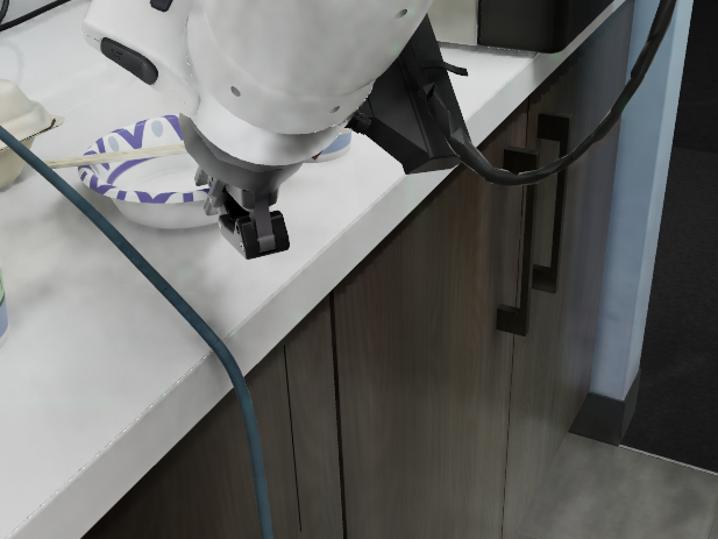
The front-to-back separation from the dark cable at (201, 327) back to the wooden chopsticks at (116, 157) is 13.3 cm.
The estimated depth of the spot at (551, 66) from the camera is 102.1 cm.
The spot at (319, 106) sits 41.4 cm from the camera.
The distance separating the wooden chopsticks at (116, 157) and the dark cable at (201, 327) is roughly 19.1 cm.
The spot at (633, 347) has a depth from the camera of 165.2 cm.
